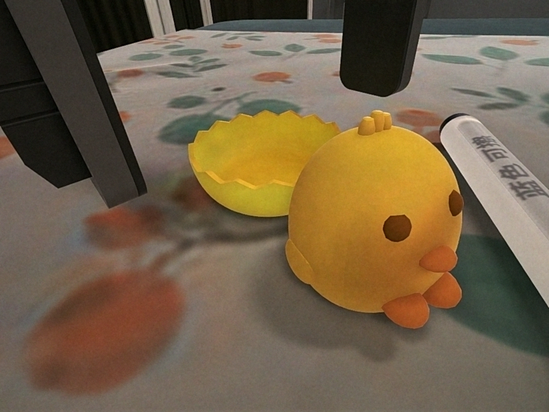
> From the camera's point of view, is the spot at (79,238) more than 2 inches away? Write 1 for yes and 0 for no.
1
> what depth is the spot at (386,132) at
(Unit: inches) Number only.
2.0
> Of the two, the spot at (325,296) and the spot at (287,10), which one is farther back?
spot at (287,10)
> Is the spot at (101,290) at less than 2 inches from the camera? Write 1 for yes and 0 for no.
0
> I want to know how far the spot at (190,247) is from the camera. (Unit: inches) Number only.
3.1
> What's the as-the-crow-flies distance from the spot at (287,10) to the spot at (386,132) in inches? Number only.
53.9
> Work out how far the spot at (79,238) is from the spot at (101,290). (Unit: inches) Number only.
0.9
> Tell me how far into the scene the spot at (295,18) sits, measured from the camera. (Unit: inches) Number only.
48.5
